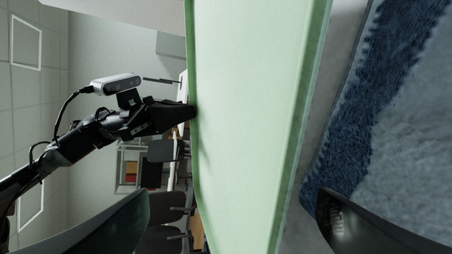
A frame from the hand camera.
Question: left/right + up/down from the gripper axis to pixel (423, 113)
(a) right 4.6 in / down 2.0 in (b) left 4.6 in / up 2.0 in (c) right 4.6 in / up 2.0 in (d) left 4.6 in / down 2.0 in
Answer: c

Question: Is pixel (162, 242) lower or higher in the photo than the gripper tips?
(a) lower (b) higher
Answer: a

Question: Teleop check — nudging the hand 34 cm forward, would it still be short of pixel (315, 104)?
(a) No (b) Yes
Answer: a

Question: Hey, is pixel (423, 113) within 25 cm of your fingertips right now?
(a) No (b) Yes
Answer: b

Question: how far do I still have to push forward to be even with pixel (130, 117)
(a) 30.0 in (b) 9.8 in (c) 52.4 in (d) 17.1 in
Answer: b

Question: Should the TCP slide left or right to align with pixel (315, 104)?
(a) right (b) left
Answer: a

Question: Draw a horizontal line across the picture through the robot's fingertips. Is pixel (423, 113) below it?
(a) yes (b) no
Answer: b

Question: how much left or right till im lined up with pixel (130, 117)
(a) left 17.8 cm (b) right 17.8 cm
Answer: a

